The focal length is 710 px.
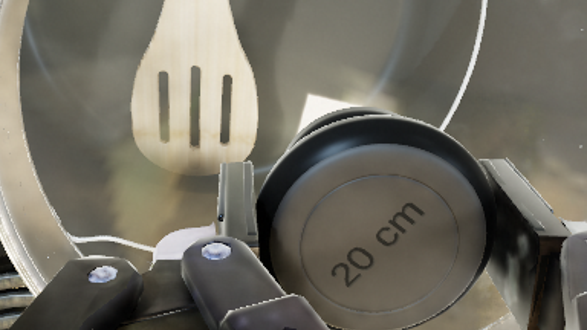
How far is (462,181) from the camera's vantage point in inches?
5.66

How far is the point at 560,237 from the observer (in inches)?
5.17

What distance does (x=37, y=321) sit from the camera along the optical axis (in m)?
0.10

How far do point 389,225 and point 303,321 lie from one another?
55 millimetres

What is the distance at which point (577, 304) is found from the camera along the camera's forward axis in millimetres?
103

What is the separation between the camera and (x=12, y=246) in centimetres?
20.0

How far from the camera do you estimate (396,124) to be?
0.14 meters

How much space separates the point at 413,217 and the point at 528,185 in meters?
0.03

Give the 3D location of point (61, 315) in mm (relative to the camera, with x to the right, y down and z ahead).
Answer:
(-34, 22, 102)

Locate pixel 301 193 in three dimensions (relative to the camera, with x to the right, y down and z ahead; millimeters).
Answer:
(2, 6, 142)

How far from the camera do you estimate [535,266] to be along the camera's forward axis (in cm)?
13.3

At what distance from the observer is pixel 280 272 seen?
150 mm

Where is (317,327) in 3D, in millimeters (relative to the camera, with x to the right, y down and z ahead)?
(3, 21, 94)

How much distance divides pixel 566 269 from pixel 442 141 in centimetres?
3.6

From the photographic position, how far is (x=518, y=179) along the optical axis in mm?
153

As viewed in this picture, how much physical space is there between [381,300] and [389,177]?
0.03m
